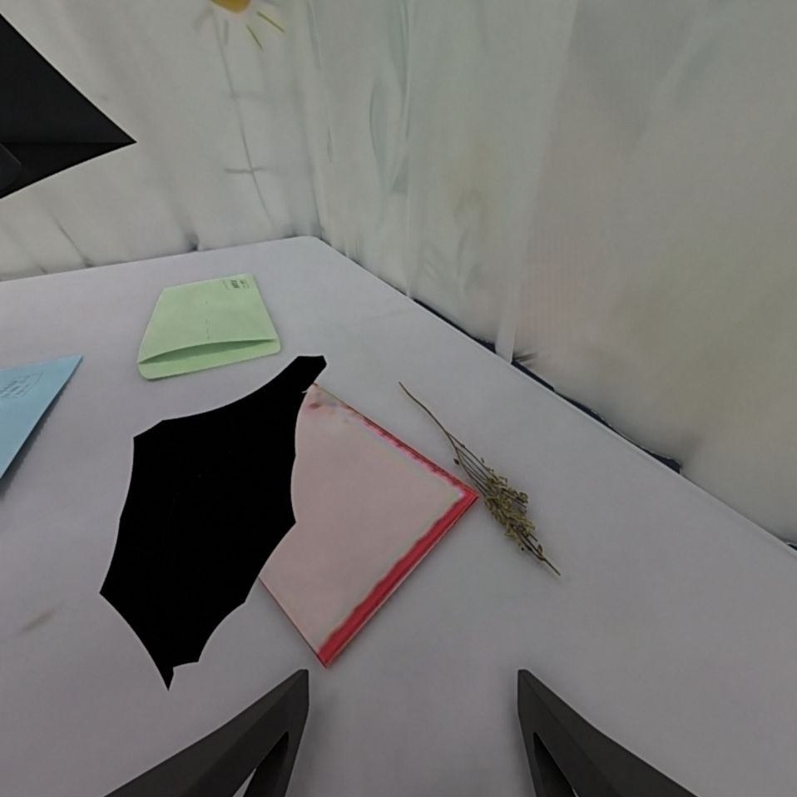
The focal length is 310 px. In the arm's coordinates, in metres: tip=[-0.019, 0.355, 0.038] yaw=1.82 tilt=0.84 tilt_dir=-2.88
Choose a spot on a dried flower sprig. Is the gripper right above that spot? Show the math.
Dried flower sprig: pixel (504, 509)
Where the gripper would land: (415, 697)
Gap right in the image ≈ 0.045 m
Gap up in the image ≈ 0.074 m
Image right, in the arm's axes = (cos(yaw), sin(yaw)) = (cos(1.82), sin(1.82)) = (-0.247, 0.969)
Image up, in the arm's axes = (-sin(yaw), cos(yaw)) = (-0.969, -0.247)
Move = gap right × image right + gap up × image up = 0.045 × (-0.247, 0.969) + 0.074 × (-0.969, -0.247) = (-0.083, 0.025) m
New position = tip + move = (-0.019, 0.355) + (-0.083, 0.025) = (-0.102, 0.380) m
Length of the move = √((-0.083)² + 0.025²) = 0.087 m
Lined up (within 0.02 m)? 0.087 ≥ 0.02, so no
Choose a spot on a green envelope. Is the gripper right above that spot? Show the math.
Green envelope: pixel (233, 309)
Where the gripper would land: (415, 697)
Gap right in the image ≈ -0.205 m
Gap up in the image ≈ 0.316 m
Image right, in the arm's axes = (cos(yaw), sin(yaw)) = (cos(1.82), sin(1.82)) = (-0.247, 0.969)
Image up, in the arm's axes = (-sin(yaw), cos(yaw)) = (-0.969, -0.247)
Move = gap right × image right + gap up × image up = -0.205 × (-0.247, 0.969) + 0.316 × (-0.969, -0.247) = (-0.256, -0.277) m
New position = tip + move = (-0.019, 0.355) + (-0.256, -0.277) = (-0.275, 0.078) m
Length of the move = √((-0.256)² + (-0.277)²) = 0.377 m
Lined up (within 0.02 m)? 0.377 ≥ 0.02, so no
